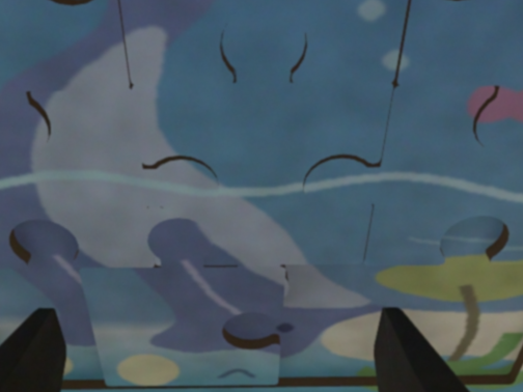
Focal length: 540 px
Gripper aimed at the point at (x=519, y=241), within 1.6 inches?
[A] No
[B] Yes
A
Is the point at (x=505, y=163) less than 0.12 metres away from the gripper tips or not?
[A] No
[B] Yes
B
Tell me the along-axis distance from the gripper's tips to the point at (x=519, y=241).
8 millimetres
